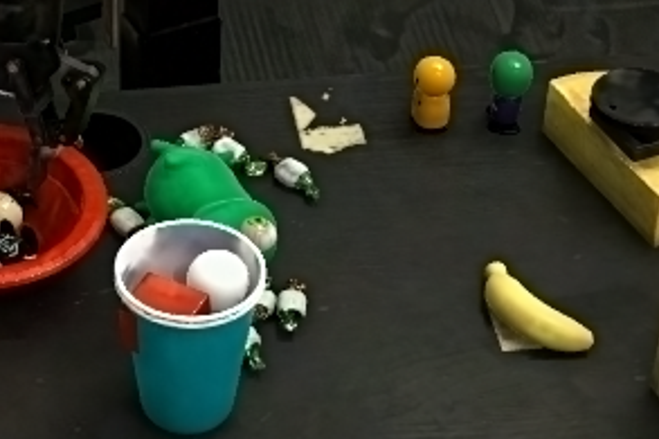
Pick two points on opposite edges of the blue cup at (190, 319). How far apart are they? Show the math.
Physical size ≈ 14.0 cm
Endpoints: (190, 221), (190, 433)
Size in pixels = 433 − 221 = 212 px
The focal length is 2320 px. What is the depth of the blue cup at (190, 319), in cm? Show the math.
Distance from the camera = focal length × physical size ÷ size in pixels = 2320 × 14.0 ÷ 212 = 153.2 cm
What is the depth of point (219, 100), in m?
1.80
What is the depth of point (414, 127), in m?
1.77
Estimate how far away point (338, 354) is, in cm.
158.4
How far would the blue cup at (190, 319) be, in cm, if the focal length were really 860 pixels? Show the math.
Distance from the camera = focal length × physical size ÷ size in pixels = 860 × 14.0 ÷ 212 = 56.8 cm
